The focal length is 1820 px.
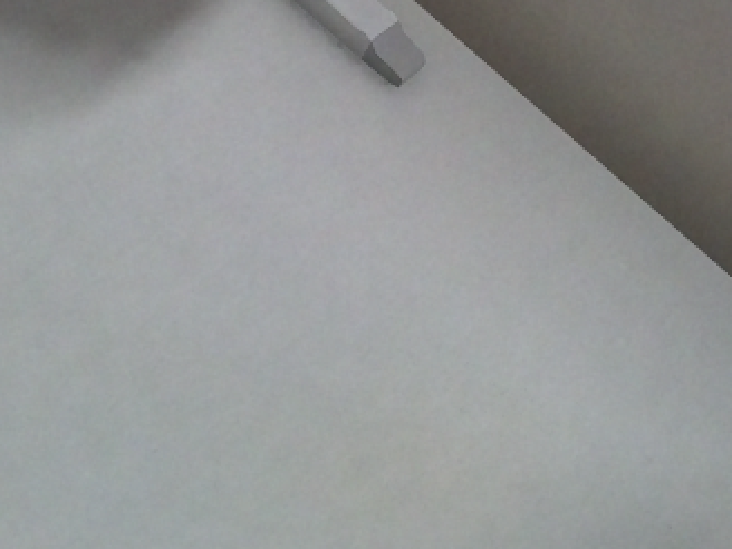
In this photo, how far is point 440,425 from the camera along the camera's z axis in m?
0.687

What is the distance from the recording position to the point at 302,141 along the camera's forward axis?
2.522 ft

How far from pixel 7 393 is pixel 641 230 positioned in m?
0.380

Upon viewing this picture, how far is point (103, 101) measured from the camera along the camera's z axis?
715 millimetres

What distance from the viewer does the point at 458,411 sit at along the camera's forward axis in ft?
2.291

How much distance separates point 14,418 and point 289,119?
0.242 meters

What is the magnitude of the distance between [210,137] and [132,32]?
6.2cm

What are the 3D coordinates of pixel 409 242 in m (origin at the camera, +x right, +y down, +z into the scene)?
(0.018, -0.014, 0.759)

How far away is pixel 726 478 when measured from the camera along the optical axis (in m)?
0.761

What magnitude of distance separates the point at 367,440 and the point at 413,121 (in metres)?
0.213

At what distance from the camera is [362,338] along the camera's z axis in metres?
0.698

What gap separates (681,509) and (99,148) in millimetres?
270

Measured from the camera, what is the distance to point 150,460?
0.595 metres

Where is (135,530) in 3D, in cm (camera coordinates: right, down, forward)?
(-7.3, 8.0, 57.1)

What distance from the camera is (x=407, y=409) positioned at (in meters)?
0.683

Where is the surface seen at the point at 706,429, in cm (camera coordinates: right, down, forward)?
(14.3, 6.5, 77.8)

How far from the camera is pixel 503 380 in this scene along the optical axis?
727mm

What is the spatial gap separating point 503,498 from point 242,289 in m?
0.124
